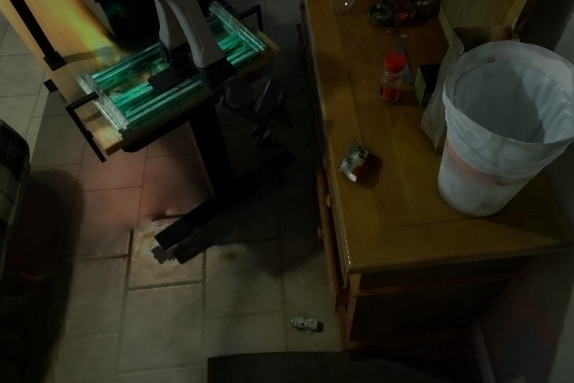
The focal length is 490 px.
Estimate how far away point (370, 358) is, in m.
1.748
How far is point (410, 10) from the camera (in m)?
1.461
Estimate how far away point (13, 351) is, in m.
1.705
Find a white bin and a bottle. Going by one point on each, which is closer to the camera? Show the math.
White bin: at (530, 99), depth ≈ 97.4 cm
Bottle: at (387, 95), depth ≈ 124.5 cm
Compare the depths: 97.4 < 124.5
Closer: white bin
